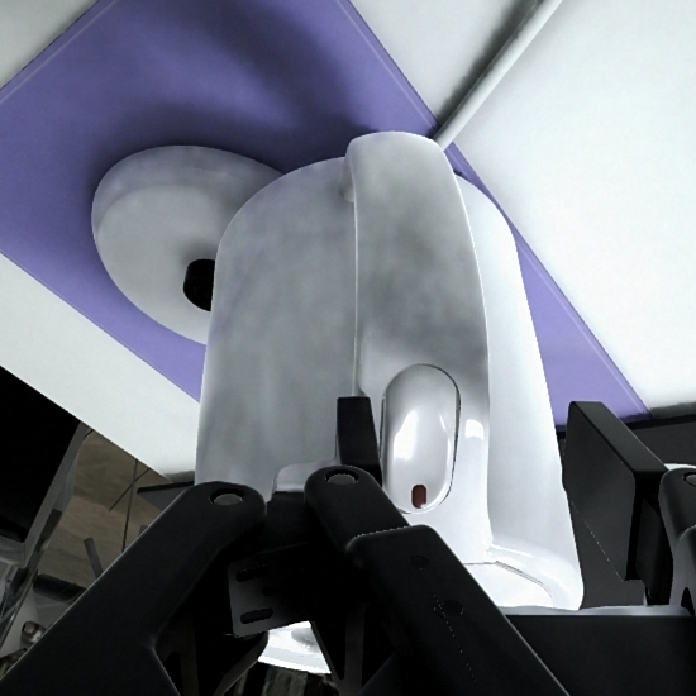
[INFO] distance the surface at (x=397, y=584) to the surface at (x=137, y=542) (millimeters): 38
[INFO] camera distance the surface at (x=519, y=357) minus the surface at (x=346, y=433) (millimeters): 98
[INFO] viewer distance to the surface at (x=397, y=584) (millimeters): 89
